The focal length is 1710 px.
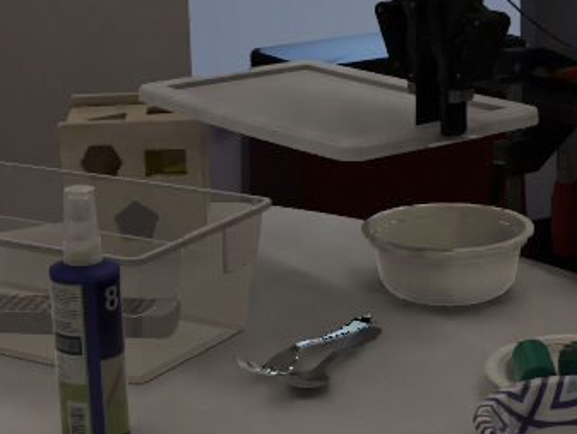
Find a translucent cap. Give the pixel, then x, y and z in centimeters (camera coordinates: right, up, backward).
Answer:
[79, 204], at (-14.5, 0.8, -118.1)

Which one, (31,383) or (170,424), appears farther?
(31,383)

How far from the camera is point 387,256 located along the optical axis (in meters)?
1.51

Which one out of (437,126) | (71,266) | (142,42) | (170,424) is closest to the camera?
(71,266)

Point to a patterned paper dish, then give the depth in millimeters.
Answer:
(545, 414), 1229 millimeters

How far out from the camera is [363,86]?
5.098 ft

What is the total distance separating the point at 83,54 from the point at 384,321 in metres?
1.58

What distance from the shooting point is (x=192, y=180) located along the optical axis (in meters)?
1.65

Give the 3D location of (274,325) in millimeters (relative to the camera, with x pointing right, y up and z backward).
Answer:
(-12, -94, -1485)

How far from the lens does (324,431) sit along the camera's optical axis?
1256mm

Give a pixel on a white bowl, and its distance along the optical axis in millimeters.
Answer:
(449, 234), 1611 millimeters

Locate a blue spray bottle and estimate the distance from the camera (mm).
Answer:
(86, 419), 1210 mm

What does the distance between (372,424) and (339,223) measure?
0.54 meters

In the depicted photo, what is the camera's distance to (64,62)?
2941 millimetres

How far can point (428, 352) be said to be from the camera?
140.7 cm

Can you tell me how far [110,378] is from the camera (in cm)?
120.7

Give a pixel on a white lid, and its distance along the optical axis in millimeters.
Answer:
(302, 96), 1514 millimeters

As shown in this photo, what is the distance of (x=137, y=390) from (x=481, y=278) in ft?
1.10

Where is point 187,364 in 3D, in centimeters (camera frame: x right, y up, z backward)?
(-8.3, -12.1, -139.8)

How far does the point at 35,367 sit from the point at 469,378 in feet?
1.17

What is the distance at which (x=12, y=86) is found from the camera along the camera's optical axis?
9.522 feet

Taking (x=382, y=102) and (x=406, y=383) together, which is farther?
(x=382, y=102)
